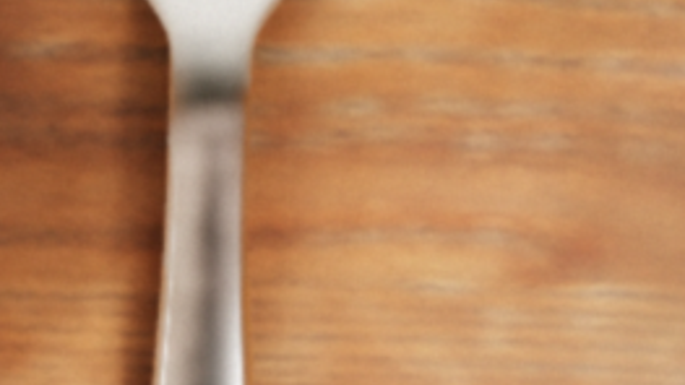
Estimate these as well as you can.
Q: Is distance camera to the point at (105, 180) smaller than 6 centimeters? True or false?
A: false
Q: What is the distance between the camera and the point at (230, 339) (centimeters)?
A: 14.2 centimeters
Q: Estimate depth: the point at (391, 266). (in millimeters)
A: 153 millimeters
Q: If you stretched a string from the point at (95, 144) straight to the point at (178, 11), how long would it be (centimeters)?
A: 1.7 centimeters
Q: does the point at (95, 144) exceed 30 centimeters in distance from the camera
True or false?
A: false
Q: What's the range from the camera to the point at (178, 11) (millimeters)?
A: 146 millimeters
